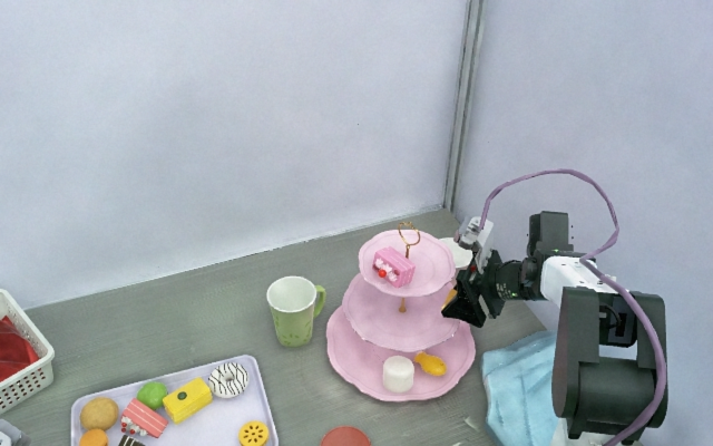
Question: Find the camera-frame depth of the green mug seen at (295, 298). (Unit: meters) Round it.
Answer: 1.14 m.

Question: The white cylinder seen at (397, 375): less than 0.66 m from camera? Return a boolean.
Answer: False

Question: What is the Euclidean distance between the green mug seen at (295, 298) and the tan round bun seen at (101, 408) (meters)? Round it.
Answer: 0.37 m.

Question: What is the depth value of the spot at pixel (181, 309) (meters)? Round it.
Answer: 1.20 m.

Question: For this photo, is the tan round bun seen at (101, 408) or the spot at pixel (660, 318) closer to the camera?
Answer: The spot at pixel (660, 318).

